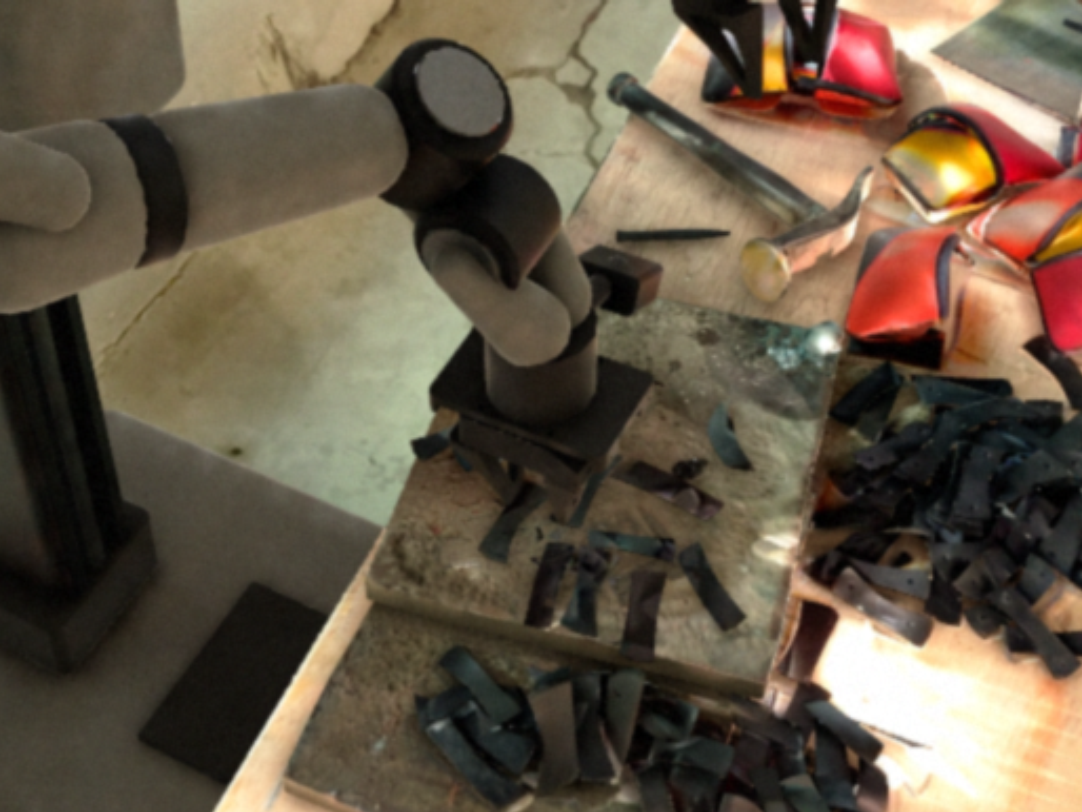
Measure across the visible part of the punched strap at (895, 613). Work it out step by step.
Actual span ~ 6.0 cm
Edges: (836, 578), (930, 634)
Span in the image = sqrt((930 - 836)**2 + (634 - 578)**2) = 109 px
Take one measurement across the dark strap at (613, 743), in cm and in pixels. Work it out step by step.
Actual span ~ 6.4 cm
Edges: (605, 786), (629, 669)
Span in the image = sqrt((629 - 605)**2 + (786 - 669)**2) = 119 px
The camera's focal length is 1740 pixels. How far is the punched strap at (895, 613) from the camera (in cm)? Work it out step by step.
Depth = focal length * actual span / span in the image = 1740 * 6.0 / 109 = 95.8 cm
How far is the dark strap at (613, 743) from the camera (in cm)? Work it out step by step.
Depth = focal length * actual span / span in the image = 1740 * 6.4 / 119 = 93.6 cm
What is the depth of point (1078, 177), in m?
1.152
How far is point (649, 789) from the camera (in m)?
0.910
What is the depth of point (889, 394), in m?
1.083
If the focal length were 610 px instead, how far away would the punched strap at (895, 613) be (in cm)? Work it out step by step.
Depth = focal length * actual span / span in the image = 610 * 6.0 / 109 = 33.6 cm
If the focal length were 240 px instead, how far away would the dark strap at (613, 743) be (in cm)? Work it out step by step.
Depth = focal length * actual span / span in the image = 240 * 6.4 / 119 = 12.9 cm
